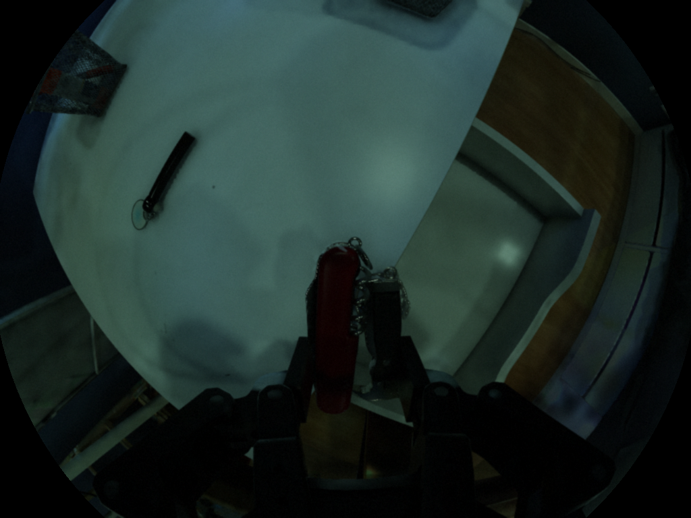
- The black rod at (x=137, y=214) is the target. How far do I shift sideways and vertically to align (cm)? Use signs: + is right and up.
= (-18.2, 7.3)
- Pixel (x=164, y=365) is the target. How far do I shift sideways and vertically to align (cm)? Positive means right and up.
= (-17.9, -7.0)
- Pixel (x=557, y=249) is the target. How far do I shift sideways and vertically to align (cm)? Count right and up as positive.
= (23.9, 3.5)
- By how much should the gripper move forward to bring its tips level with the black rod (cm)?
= 5.5
